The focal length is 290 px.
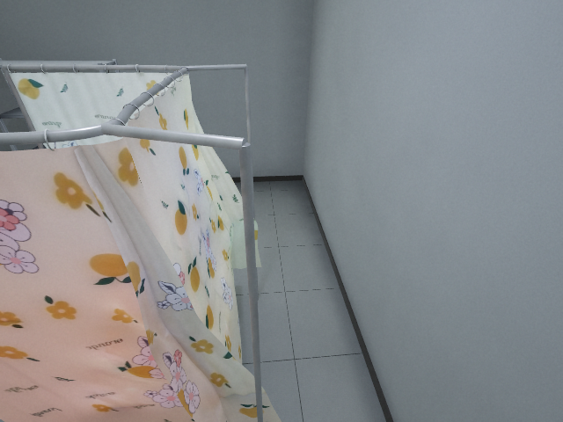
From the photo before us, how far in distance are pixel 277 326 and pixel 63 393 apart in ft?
4.74

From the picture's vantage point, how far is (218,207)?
1677 millimetres

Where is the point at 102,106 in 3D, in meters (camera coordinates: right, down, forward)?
(-0.893, -0.520, 1.434)

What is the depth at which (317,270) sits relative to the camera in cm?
271.3

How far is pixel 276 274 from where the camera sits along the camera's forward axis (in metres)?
2.66

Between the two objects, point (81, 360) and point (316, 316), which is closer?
point (81, 360)

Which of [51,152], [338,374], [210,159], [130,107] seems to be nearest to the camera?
[51,152]

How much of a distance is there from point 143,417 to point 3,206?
992mm

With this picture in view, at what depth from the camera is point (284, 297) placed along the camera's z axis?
2.44 m

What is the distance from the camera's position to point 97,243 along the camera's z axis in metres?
0.66

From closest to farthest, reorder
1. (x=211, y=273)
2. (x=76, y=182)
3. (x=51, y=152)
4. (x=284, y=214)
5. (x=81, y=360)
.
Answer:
(x=51, y=152)
(x=76, y=182)
(x=81, y=360)
(x=211, y=273)
(x=284, y=214)

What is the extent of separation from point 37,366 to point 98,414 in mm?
363

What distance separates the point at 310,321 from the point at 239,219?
1.02m

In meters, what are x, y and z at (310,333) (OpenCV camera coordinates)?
(0.221, 0.921, 2.157)

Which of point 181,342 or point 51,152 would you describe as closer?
point 51,152

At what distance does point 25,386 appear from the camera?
92.3 centimetres

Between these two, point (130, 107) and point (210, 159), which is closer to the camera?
point (130, 107)

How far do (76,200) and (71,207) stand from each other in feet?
0.07

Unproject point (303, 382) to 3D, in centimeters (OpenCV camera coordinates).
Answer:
(13.9, 111.3, 186.1)

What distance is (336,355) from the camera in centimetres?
201.6

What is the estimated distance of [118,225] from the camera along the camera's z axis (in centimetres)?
64.9

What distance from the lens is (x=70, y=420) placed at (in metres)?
1.09

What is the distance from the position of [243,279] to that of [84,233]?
6.703 feet
